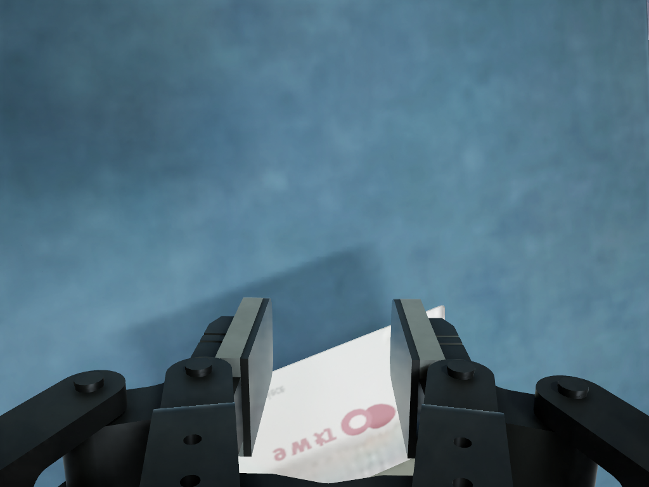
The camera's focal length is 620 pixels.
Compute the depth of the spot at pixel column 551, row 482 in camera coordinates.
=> 10.7cm
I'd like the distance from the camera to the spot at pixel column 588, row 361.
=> 29.8cm
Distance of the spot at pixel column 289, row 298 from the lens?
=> 26.1cm
